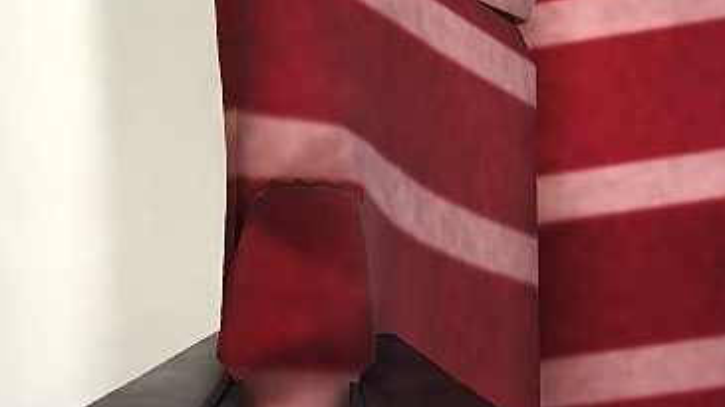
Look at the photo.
Q1. Please report the distance between the lens and point (594, 22).
A1. Seen from the camera, point (594, 22) lies at a depth of 19.5 cm.

Q2. What depth does the camera see point (330, 68) at?
A2. Point (330, 68) appears at a camera distance of 13.9 cm.

Q3. How far does point (531, 362) sit from point (330, 68)?
A3. Point (531, 362) lies at a distance from point (330, 68) of about 6.3 cm.

Q4. For this image, determine the depth of point (507, 94).
A4. Seen from the camera, point (507, 94) lies at a depth of 18.6 cm.

